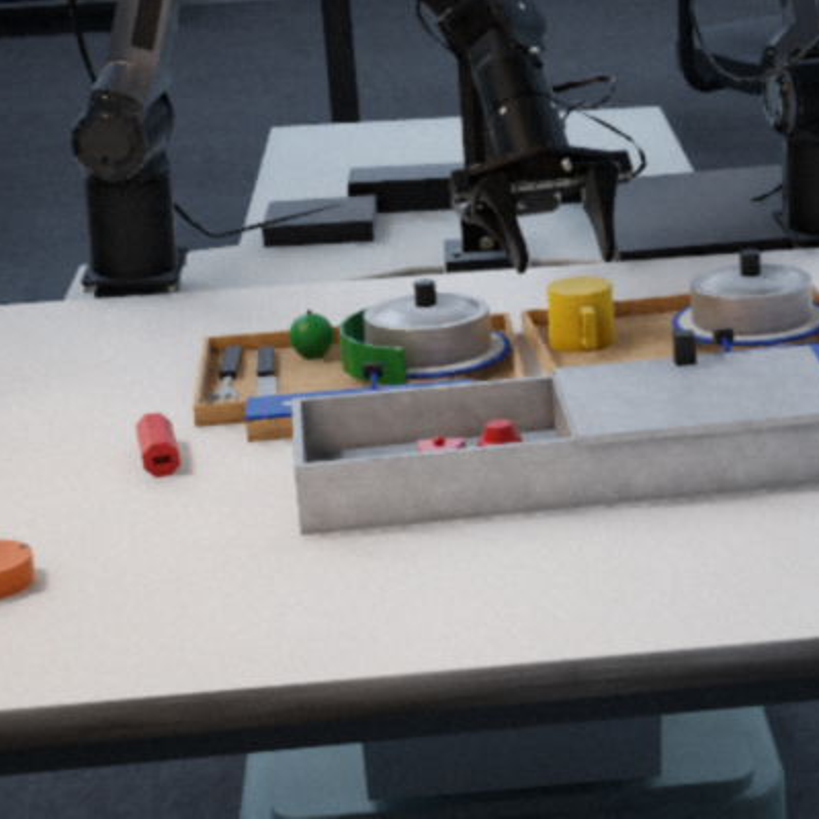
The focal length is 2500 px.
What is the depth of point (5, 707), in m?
1.354
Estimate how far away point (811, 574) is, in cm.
149.0
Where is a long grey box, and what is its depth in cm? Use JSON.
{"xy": [682, 437], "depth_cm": 160.3}
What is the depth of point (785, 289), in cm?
189.4
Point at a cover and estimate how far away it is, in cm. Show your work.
Position in the image: (414, 316)
Edges: (364, 323), (490, 323)
Apparent size = 490 − 364 = 126 px
Physical size ≈ 9.3 cm
Distance = focal length × physical size ÷ apparent size = 2500 × 9.3 ÷ 126 = 184.5 cm
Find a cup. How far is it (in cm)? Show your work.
Position in the image: (572, 326)
Edges: (548, 314), (613, 314)
Apparent size = 613 − 548 = 65 px
Physical size ≈ 4.9 cm
Distance = focal length × physical size ÷ apparent size = 2500 × 4.9 ÷ 65 = 188.5 cm
